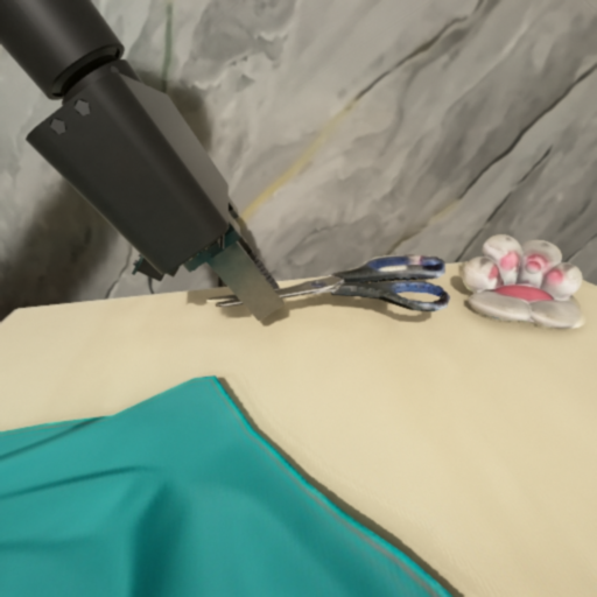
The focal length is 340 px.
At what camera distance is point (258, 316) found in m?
0.246

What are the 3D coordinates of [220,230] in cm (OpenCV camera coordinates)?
(-3.7, -3.2, 16.0)

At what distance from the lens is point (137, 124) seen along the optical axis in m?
0.133

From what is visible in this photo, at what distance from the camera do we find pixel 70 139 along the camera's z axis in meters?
0.129

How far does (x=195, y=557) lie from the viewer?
120 mm

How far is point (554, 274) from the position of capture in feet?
0.909

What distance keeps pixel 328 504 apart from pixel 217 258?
0.150m

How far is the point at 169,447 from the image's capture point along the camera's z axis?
0.521 ft

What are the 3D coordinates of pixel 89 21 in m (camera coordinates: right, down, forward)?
(-0.098, -0.130, 0.158)

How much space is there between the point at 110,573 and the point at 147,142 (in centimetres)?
15.8

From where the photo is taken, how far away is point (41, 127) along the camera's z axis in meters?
0.126

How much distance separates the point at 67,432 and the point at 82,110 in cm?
15.3

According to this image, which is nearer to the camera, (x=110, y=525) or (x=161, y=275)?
(x=110, y=525)

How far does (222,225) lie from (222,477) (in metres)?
0.114

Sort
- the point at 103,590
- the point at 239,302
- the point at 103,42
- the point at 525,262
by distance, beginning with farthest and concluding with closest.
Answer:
1. the point at 525,262
2. the point at 239,302
3. the point at 103,42
4. the point at 103,590

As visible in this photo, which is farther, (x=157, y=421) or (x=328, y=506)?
(x=157, y=421)

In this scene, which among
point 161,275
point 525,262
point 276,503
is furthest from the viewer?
point 525,262

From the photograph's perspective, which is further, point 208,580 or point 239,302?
point 239,302

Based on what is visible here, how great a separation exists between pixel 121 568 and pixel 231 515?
0.039 meters

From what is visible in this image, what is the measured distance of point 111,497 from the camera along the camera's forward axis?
0.450 ft

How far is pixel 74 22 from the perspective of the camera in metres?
0.154

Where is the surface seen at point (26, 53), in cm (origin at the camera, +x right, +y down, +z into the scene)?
(-12.5, -11.3, 15.5)
